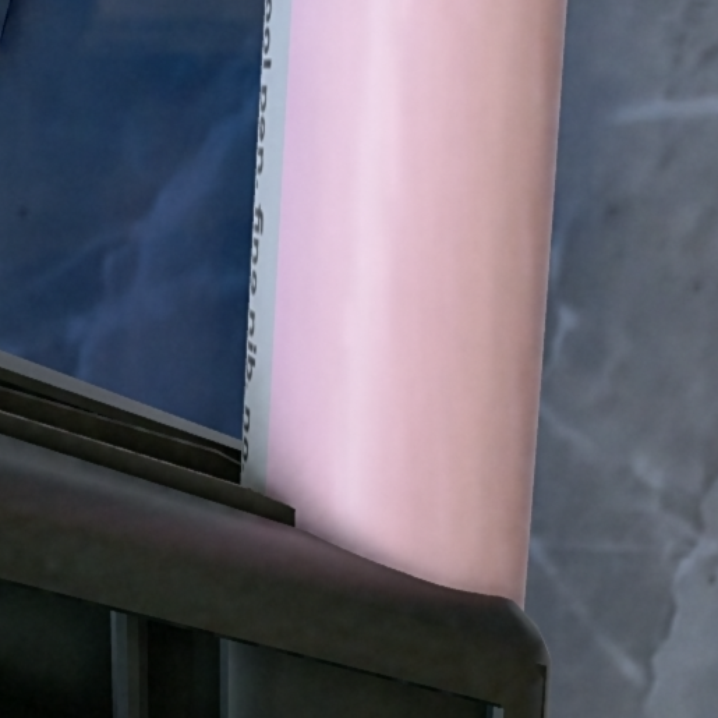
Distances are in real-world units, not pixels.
So how far is the spot at (411,648) from the spot at (669,301)?
Close to 13.5 centimetres.
Not the pixel distance, the real one: how far is the spot at (662,600) from the spot at (701,275)?
Close to 4.3 centimetres.
Which of the spot at (417,52) or the spot at (662,600) is the shorter distance from the camera?
The spot at (417,52) is in front.
Of the spot at (701,275) and the spot at (411,648), which is a longer way from the camera?
The spot at (701,275) lies farther out.
Quick one: how much further out is the spot at (676,117) than the spot at (39,681)?
12.2 centimetres behind.
Range to the spot at (669,301)?
18.5 centimetres.
